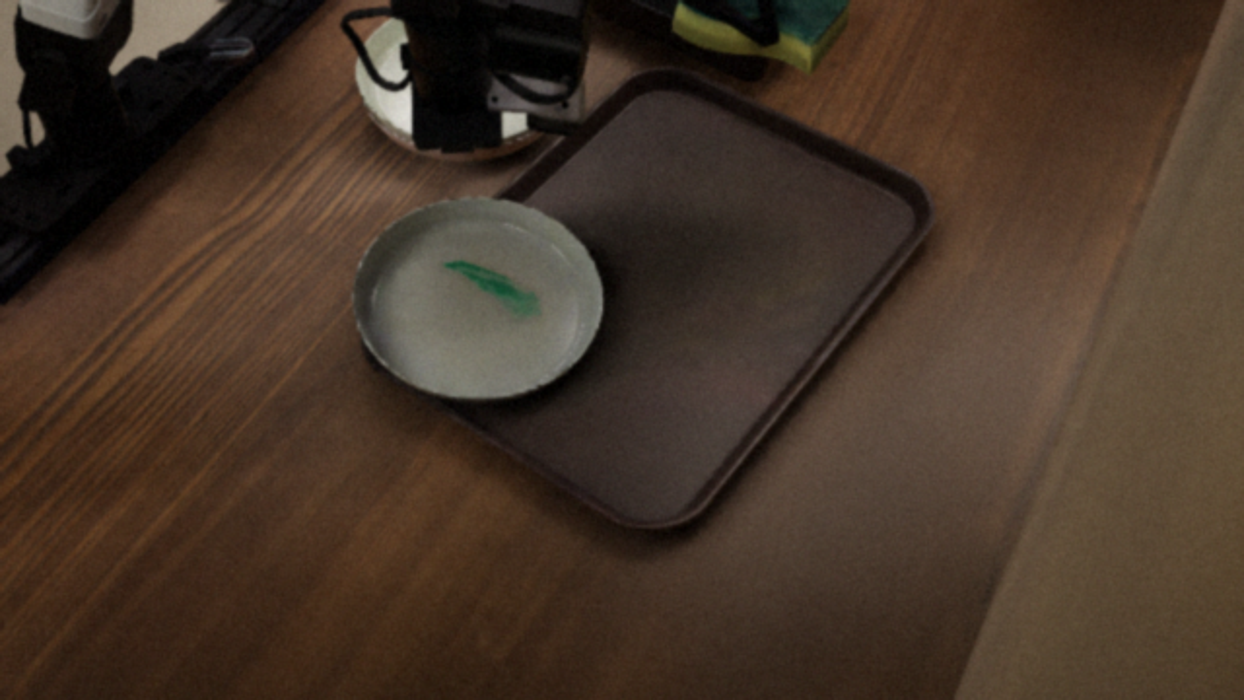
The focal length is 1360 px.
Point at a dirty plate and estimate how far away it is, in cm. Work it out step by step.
Pixel: (424, 302)
Edge pixels: (352, 299), (602, 299)
Apparent size = 602 - 352 = 250 px
Actual size ≈ 18.5 cm
Distance = focal length × actual size / apparent size = 1360 × 18.5 / 250 = 100.6 cm
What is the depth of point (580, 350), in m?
1.00
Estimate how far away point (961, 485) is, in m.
0.95
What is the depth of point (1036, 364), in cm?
101.1
